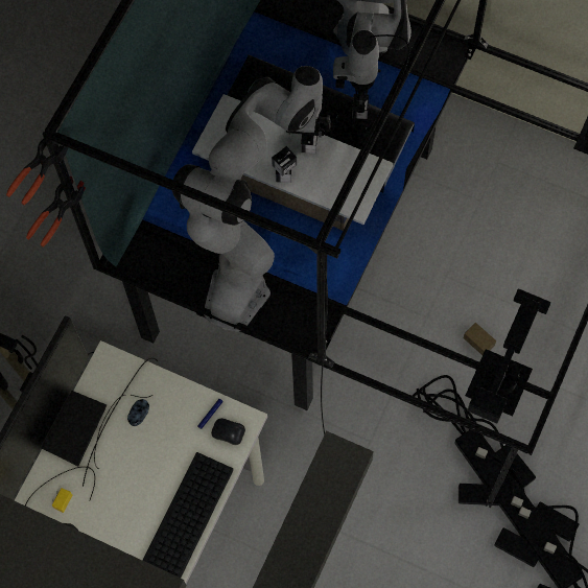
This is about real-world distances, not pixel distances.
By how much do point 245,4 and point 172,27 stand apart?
1.993ft

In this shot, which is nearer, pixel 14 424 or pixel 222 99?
pixel 14 424

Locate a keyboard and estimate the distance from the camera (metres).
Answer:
[180,531], 4.140 metres

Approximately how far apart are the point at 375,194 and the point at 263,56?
2.298 ft

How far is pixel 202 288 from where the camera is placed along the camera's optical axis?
14.493ft

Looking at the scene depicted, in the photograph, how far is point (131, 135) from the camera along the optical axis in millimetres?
4187

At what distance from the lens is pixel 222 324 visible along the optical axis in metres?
4.359

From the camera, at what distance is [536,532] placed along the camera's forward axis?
15.822 ft

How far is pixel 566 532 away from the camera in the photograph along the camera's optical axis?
4.830 metres

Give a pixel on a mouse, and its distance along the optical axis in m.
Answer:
(228, 434), 4.229 m

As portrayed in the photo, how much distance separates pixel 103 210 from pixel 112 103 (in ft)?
1.322

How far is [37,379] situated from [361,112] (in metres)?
1.294

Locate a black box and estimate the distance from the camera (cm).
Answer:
(282, 166), 423.6 cm

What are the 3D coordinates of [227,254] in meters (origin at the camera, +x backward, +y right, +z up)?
(-4.071, -0.187, 0.111)

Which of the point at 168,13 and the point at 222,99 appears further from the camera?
the point at 222,99

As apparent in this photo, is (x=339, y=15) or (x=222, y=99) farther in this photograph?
(x=339, y=15)

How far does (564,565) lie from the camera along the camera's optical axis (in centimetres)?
478.0

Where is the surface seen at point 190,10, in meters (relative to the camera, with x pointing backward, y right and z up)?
(-4.244, -0.301, 0.825)

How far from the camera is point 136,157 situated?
169.68 inches

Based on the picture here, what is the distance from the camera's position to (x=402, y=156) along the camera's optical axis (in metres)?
4.570

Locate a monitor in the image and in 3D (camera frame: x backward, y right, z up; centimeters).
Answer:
(73,422), at (-427.8, -64.7, -37.7)
